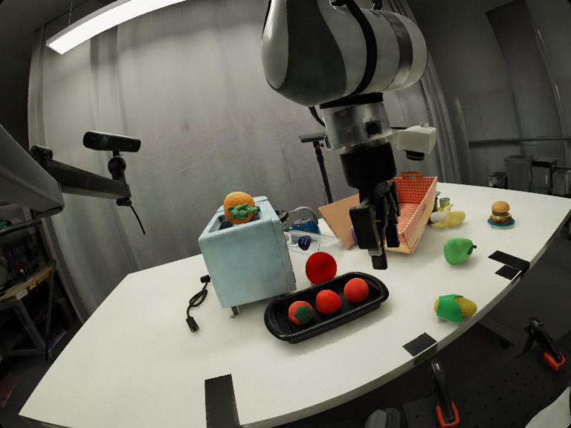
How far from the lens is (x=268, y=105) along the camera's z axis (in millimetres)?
1490

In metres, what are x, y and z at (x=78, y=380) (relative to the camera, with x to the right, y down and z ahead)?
(-0.474, 0.382, 0.318)

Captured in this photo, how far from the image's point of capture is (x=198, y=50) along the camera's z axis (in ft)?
4.35

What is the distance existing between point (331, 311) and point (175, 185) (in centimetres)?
127.0

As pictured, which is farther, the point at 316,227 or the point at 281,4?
the point at 316,227

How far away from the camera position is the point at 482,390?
0.20 metres

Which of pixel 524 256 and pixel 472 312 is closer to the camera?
pixel 472 312

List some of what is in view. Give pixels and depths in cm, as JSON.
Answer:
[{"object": "toy hamburger", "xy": [502, 218], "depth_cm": 54.3}, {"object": "pineapple plush", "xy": [241, 211], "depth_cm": 54.8}, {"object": "red fruit", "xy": [326, 296], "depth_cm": 44.8}, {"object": "toaster oven", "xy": [265, 271], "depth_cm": 51.9}]

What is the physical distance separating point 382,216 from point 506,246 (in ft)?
1.59

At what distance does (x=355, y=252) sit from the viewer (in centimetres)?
72.3

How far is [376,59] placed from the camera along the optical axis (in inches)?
6.70

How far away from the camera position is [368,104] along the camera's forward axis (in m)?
0.27

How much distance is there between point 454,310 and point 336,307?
0.23m

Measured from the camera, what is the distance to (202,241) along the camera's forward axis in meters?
0.49

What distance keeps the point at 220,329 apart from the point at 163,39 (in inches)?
69.15

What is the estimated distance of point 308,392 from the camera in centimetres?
28.8

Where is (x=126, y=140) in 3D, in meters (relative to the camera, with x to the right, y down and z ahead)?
(-0.312, -0.146, 0.395)

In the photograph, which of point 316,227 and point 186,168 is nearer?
point 316,227
